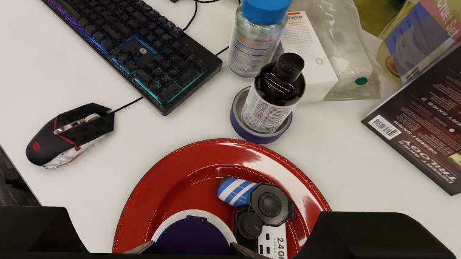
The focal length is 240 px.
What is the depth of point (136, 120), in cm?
36.3
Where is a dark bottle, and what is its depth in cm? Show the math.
Pixel: (268, 93)
Endpoints: (249, 89), (293, 108)
Size in the image = sqrt((293 - 249)^2 + (108 - 89)^2) = 48 px
Actual size ≈ 5.6 cm
Depth = focal length * actual size / size in the image = 240 * 5.6 / 48 = 28.0 cm
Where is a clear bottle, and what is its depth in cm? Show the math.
Pixel: (262, 43)
Endpoints: (230, 37), (276, 47)
Size in the image = sqrt((276 - 230)^2 + (47 - 37)^2) = 47 px
Actual size ≈ 6.9 cm
Depth = focal length * actual size / size in the image = 240 * 6.9 / 47 = 35.2 cm
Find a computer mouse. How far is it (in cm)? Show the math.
Pixel: (67, 139)
Endpoints: (56, 116), (83, 152)
Size in the image = sqrt((83 - 56)^2 + (152 - 116)^2) = 45 px
Actual size ≈ 6.2 cm
Depth = focal length * actual size / size in the image = 240 * 6.2 / 45 = 33.1 cm
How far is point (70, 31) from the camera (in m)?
0.45
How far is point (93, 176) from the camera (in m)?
0.32
